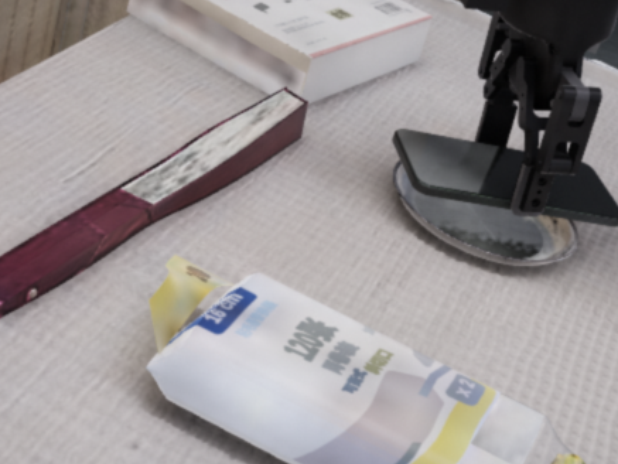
Q1. What's the depth to the white box located at (224, 17)? Answer in a sentence.
A1. The white box located at (224, 17) lies at roughly 36.1 inches from the camera.

Q2. what is distance between the white box located at (224, 17) and the black smartphone located at (419, 152)
Answer in a sentence.
A2. The 3D distance between the white box located at (224, 17) and the black smartphone located at (419, 152) comes to 8.1 inches.

Q3. Find the distance between the dark red case located at (72, 246) and the camera. Answer in a sentence.
A3. In this image, the depth of the dark red case located at (72, 246) is roughly 25.3 inches.

Q4. Guess how far the point at (38, 293) is from the lens. Answer in a sentence.
A4. In camera coordinates, the point at (38, 293) has a depth of 24.3 inches.

Q5. In terms of depth, which comes first from the camera: the point at (467, 443) or the black smartphone located at (419, 152)? Answer in a sentence.
A5. Comparing the point at (467, 443) and the black smartphone located at (419, 152), the smaller distance from the camera belongs to the point at (467, 443).

Q6. In this picture, how far from the camera is the point at (501, 106)? Answer in a sentence.
A6. The picture puts the point at (501, 106) at a depth of 33.0 inches.

Q7. For my depth test, please say which of the point at (40, 272) and the point at (72, 149) is the farther object. Answer in a sentence.
A7. Between the point at (72, 149) and the point at (40, 272), the one that lies farther from the camera is the point at (72, 149).

Q8. how far away is the point at (232, 142) from the dark red case located at (72, 246)
Answer in a sentence.
A8. The straight-line distance between the dark red case located at (72, 246) and the point at (232, 142) is 6.8 inches.

